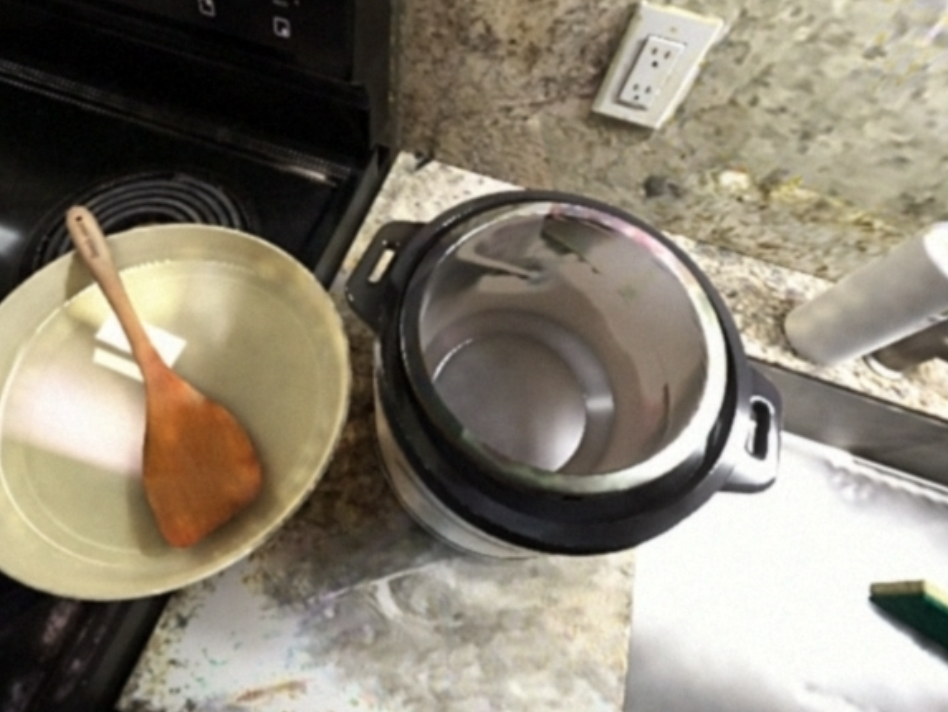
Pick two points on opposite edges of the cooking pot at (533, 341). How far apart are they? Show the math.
True span ≈ 19.7 cm
Edge pixels: (447, 233), (679, 465)
Apparent span = √((679 − 447)² + (465 − 233)²) = 328 px
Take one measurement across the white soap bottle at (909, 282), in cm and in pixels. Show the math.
True span ≈ 7.9 cm
Edge pixels: (894, 246), (928, 326)
Apparent span = √((928 − 894)² + (326 − 246)²) = 87 px
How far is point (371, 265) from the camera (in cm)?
34.4
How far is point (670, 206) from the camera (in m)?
0.596
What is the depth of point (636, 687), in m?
0.498
